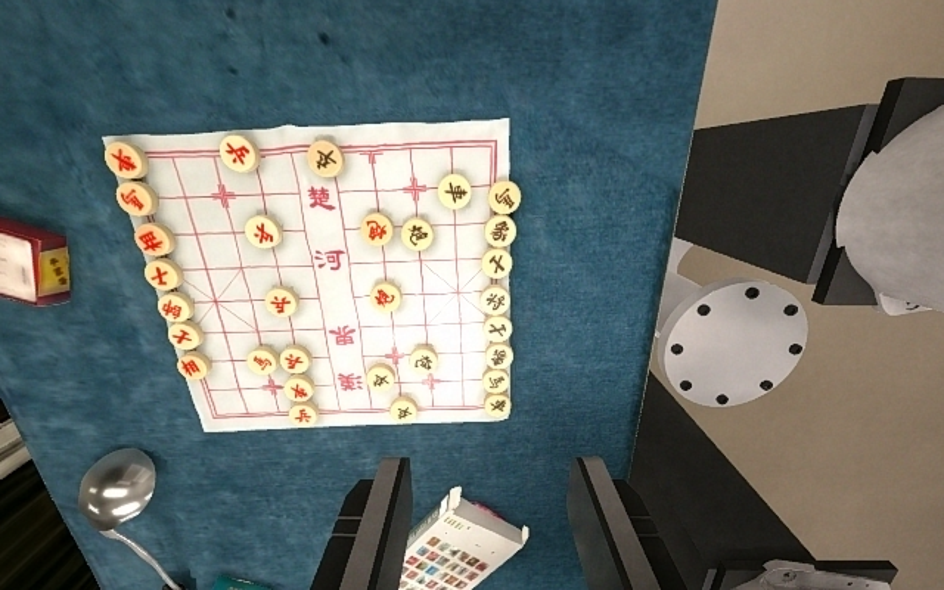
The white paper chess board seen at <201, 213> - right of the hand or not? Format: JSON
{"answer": false}

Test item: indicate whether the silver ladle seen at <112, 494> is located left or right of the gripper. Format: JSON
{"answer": "left"}

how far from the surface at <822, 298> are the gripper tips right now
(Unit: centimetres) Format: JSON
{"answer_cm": 36.8}

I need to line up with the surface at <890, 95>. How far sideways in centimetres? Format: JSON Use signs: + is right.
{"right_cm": 29.6}

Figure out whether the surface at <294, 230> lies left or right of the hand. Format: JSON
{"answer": "left"}

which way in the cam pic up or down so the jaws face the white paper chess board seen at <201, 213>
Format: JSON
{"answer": "up"}

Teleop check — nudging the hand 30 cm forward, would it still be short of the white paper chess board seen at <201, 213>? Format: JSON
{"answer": false}

